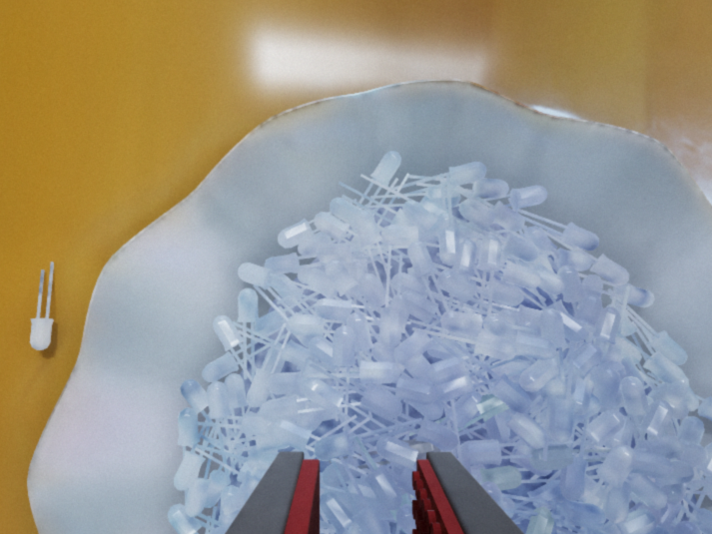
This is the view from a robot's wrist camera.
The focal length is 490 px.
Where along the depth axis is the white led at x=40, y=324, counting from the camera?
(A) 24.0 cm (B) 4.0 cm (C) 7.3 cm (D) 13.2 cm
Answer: D
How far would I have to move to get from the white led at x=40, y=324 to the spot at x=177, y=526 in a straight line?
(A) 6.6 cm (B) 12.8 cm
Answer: A
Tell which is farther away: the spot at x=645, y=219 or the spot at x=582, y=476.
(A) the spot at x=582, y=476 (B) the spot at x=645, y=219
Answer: B
